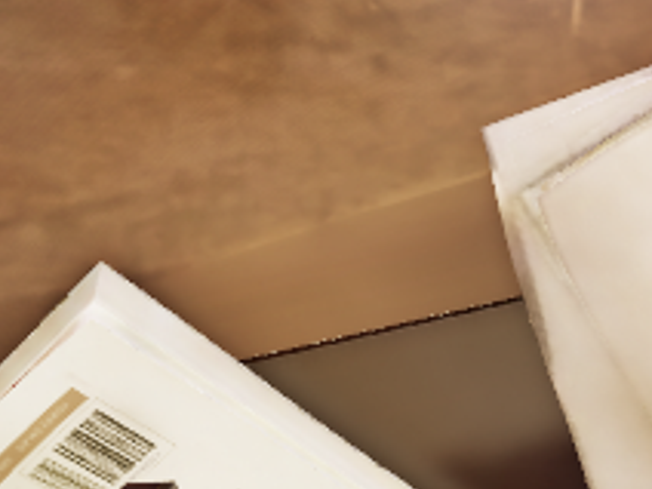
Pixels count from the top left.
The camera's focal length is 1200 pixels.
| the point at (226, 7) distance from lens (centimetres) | 38.5 |
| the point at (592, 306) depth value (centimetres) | 42.0 |
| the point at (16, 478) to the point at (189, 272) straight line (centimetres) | 8.2 |
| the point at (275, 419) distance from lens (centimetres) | 40.7 |
